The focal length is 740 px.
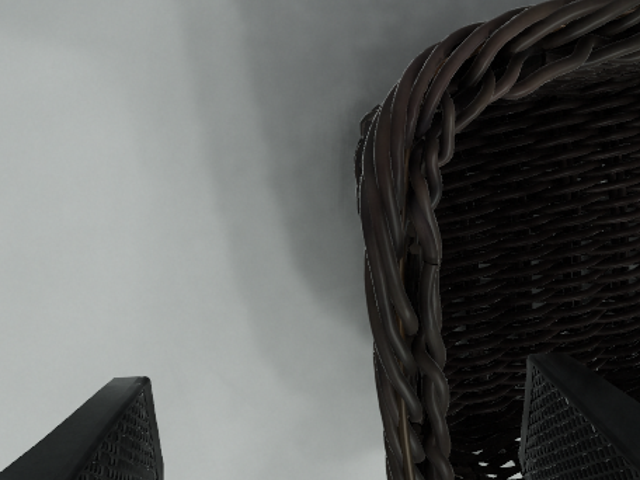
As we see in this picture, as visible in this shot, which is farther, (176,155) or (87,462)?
(176,155)

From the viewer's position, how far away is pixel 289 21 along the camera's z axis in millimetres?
240

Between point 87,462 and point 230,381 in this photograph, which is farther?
point 230,381

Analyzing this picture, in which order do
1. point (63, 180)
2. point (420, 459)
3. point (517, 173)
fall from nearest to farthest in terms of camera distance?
point (420, 459) < point (63, 180) < point (517, 173)

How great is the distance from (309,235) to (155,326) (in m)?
0.061

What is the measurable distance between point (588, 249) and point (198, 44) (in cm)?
15.3

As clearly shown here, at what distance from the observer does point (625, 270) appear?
27.8 centimetres

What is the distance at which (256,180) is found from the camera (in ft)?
0.818

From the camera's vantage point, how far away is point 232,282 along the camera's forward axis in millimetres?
256

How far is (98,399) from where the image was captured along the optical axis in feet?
0.361

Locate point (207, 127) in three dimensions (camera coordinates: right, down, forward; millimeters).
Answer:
(-36, -36, 241)

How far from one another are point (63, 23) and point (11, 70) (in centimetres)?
2.1

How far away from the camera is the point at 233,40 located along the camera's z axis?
0.237 metres

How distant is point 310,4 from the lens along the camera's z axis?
0.789 ft

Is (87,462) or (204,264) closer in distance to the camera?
(87,462)

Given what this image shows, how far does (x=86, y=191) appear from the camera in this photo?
0.772 ft

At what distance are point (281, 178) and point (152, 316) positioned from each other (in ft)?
0.210

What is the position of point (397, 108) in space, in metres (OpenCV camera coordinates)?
(0.015, -0.025, 0.145)

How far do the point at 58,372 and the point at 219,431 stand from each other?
6.1 cm

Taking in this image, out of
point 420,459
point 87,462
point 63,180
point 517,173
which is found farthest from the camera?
point 517,173

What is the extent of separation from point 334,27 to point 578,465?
0.178 meters

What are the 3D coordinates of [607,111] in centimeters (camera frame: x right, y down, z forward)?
(10.2, -4.5, 26.4)

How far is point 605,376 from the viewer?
0.295 meters
